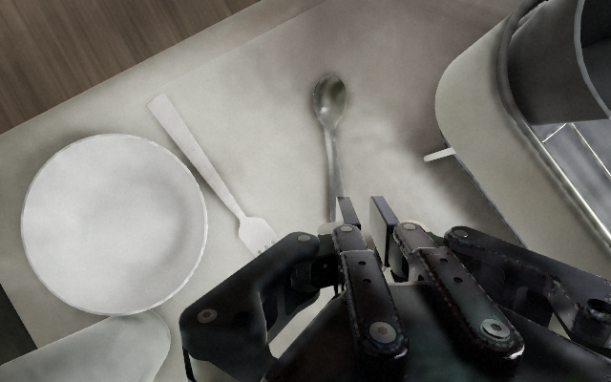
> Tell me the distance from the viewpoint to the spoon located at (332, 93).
10.5 in
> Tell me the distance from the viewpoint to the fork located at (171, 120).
10.3 in
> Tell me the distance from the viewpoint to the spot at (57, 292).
9.1 in
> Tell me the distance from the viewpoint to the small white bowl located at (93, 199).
10.2 in
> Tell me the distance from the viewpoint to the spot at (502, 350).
2.6 in
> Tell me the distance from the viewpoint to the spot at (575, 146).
9.9 in
